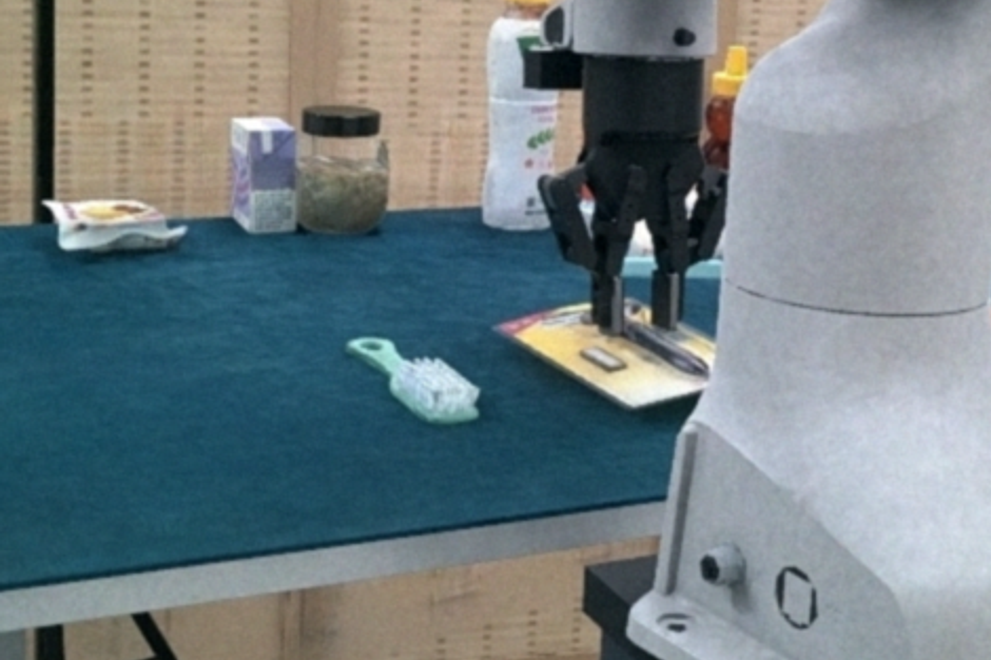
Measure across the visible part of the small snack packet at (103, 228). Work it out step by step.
True size ≈ 9.5 cm
Opposite edges: (59, 228), (187, 228)
Size in pixels = 187 - 59 = 128 px
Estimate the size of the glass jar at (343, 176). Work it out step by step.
True size ≈ 7.8 cm
Opposite edges: (343, 139), (343, 233)
Size in pixels = 233 - 139 = 94 px
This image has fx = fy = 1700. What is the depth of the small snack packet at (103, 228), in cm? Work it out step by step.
Distance from the camera = focal length · true size / size in pixels = 1700 · 9.5 / 128 = 126.2 cm
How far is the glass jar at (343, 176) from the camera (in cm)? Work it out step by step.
Distance from the camera = focal length · true size / size in pixels = 1700 · 7.8 / 94 = 141.1 cm
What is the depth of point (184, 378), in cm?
100.6
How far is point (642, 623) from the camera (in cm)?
66.5
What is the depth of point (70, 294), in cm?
117.7
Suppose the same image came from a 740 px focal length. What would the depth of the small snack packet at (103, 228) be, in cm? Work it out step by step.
Distance from the camera = focal length · true size / size in pixels = 740 · 9.5 / 128 = 54.9 cm
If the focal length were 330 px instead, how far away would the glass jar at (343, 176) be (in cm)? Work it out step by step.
Distance from the camera = focal length · true size / size in pixels = 330 · 7.8 / 94 = 27.4 cm
